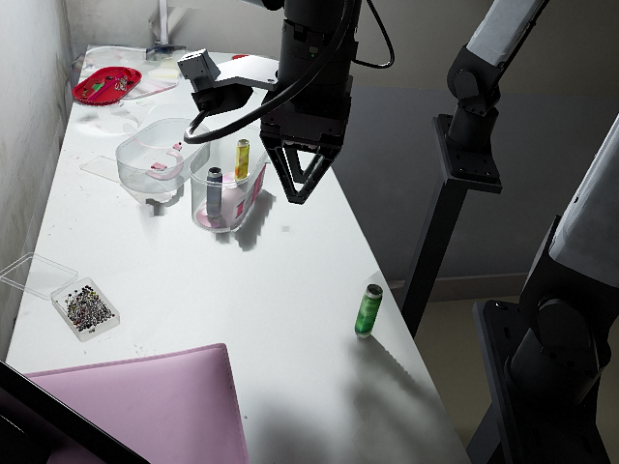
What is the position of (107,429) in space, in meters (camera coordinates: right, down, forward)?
(-0.111, 0.109, 0.298)

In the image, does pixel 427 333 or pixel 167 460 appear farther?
pixel 427 333

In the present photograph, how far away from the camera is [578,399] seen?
42.7cm

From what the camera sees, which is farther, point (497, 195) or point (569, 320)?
point (497, 195)

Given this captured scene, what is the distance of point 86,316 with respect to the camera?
1.579ft

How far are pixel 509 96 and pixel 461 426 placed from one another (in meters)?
0.850

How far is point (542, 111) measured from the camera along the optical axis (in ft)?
4.506

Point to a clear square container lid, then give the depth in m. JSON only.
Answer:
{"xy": [28, 275], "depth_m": 0.515}

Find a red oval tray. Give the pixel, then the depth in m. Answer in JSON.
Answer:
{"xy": [100, 96], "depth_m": 0.834}

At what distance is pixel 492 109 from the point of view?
783 mm

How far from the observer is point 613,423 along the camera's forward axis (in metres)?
1.436

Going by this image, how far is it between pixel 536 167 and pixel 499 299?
506mm

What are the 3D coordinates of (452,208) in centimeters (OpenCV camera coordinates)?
(23.6, -3.9, 87.7)

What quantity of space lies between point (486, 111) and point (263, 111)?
54.8 cm

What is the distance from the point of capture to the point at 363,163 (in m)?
1.349

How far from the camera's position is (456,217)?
88.7 centimetres

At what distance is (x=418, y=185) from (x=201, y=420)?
1.202 metres

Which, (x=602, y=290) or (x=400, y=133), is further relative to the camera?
(x=400, y=133)

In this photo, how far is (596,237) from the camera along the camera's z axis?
0.347 meters
